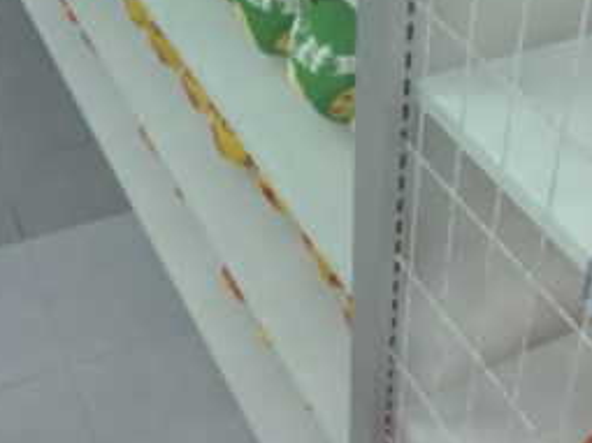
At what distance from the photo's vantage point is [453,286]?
968 millimetres

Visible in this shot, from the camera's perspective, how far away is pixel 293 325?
5.358ft

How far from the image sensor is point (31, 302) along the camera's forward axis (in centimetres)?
240.5

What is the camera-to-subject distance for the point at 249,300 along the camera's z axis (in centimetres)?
169.3

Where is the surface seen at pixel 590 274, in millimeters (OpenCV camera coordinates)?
(195, 36, 622)

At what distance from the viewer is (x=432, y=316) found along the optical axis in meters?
0.983

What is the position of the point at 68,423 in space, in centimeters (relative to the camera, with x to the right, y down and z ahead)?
(-45.5, 41.3, 213.4)

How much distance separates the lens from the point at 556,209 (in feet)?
2.116

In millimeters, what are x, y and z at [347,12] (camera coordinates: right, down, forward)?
(75, -302, 1392)

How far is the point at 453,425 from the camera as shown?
1033 mm

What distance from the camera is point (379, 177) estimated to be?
83.0 centimetres

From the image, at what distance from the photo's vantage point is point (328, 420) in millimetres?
1483
